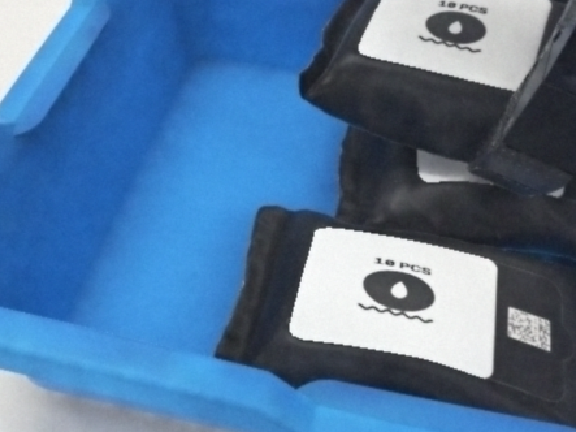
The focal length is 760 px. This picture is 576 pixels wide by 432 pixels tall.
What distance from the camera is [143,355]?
18.7 centimetres

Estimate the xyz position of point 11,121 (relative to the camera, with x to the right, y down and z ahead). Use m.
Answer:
(-0.091, -0.031, 0.255)

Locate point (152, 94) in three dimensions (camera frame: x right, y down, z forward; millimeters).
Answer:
(-60, -54, 342)

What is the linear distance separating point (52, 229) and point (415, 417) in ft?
0.488

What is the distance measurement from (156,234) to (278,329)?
0.091m

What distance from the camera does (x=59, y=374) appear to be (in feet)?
0.624

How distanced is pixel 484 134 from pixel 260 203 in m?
0.099

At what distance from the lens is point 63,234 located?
0.912ft

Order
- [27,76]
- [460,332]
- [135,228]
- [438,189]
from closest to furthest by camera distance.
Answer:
1. [460,332]
2. [27,76]
3. [438,189]
4. [135,228]

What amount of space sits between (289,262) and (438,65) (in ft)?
0.292

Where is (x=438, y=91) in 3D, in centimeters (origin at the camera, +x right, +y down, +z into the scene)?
(5.5, -4.5, 27.3)

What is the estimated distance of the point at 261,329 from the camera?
0.248m

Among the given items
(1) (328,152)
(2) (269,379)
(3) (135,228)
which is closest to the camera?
(2) (269,379)

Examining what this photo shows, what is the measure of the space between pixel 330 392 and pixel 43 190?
132 mm

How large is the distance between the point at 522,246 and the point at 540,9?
0.300 ft

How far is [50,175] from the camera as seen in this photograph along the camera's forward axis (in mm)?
271

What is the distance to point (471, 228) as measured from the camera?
28.9 cm

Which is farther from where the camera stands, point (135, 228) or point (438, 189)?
point (135, 228)

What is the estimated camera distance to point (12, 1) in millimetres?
420

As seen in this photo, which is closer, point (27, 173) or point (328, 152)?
point (27, 173)

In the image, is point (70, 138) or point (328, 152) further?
point (328, 152)

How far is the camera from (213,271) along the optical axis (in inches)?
11.78

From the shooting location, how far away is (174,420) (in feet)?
0.857
